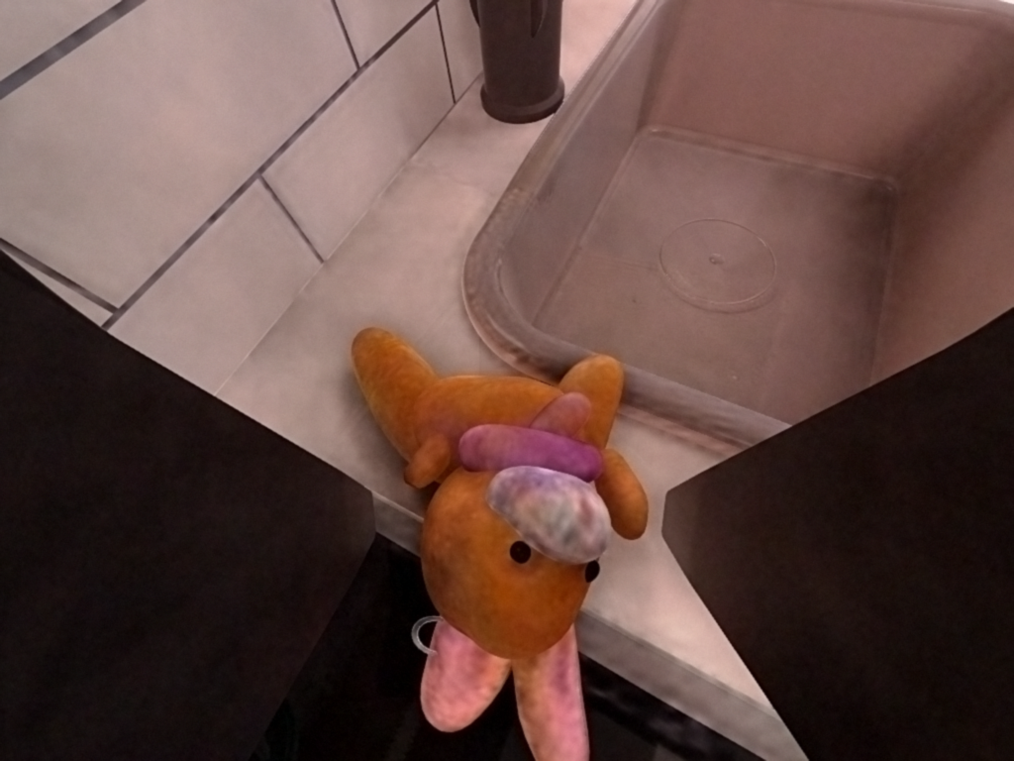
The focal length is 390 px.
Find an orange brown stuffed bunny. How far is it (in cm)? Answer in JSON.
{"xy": [496, 538], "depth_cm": 7.3}
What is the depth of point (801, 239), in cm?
21.0
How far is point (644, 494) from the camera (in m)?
0.079
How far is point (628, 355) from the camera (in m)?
0.189
